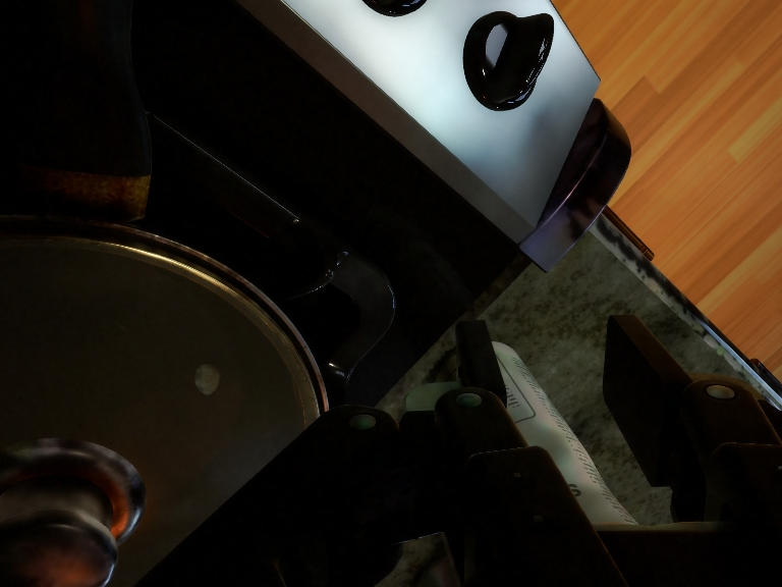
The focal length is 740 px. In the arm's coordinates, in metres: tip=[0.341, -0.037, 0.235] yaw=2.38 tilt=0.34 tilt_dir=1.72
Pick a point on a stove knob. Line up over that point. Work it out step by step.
Stove knob: at (506, 55)
Where the gripper would land: (355, 109)
Gap right in the picture ≈ 0.077 m
Gap up in the picture ≈ 0.012 m
Picture right, in the arm's axes = (cos(yaw), sin(yaw)) = (cos(2.38), sin(2.38)) = (-0.724, 0.690)
Picture up, in the arm's axes = (-sin(yaw), cos(yaw)) = (-0.690, -0.724)
Move = gap right × picture right + gap up × picture up = 0.077 × (-0.724, 0.690) + 0.012 × (-0.690, -0.724) = (-0.064, 0.044) m
Goal = tip + move = (0.341, -0.037) + (-0.064, 0.044) = (0.277, 0.007) m
Length of the move = √((-0.064)² + 0.044²) = 0.078 m
Lined up before the move (within 0.02 m)? 0.078 ≥ 0.02, so no
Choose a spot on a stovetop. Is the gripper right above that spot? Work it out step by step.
Stovetop: at (320, 246)
Where the gripper would land: (355, 109)
Gap right in the picture ≈ -0.027 m
Gap up in the picture ≈ -0.047 m
Picture right, in the arm's axes = (cos(yaw), sin(yaw)) = (cos(2.38), sin(2.38)) = (-0.724, 0.690)
Picture up, in the arm's axes = (-sin(yaw), cos(yaw)) = (-0.690, -0.724)
Move = gap right × picture right + gap up × picture up = -0.027 × (-0.724, 0.690) + (-0.047) × (-0.690, -0.724) = (0.052, 0.015) m
Goal = tip + move = (0.341, -0.037) + (0.052, 0.015) = (0.393, -0.022) m
Length of the move = √(0.052² + 0.015²) = 0.054 m
Lined up (within 0.02 m)? 0.054 ≥ 0.02, so no
